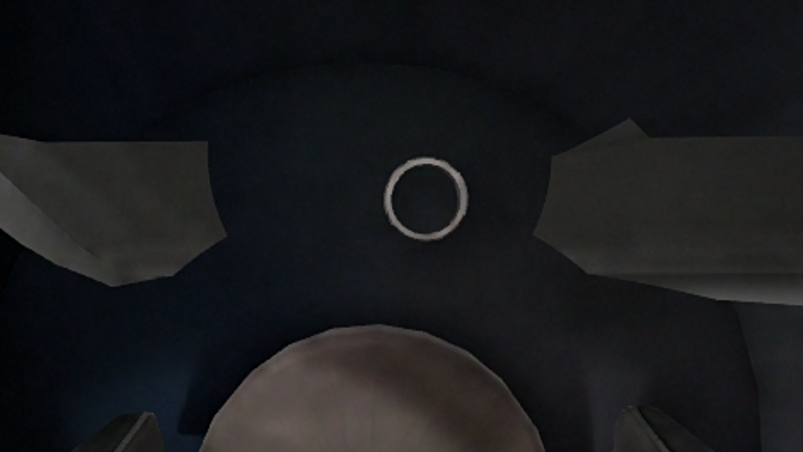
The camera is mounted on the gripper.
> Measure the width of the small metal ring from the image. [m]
Roughly 0.012 m
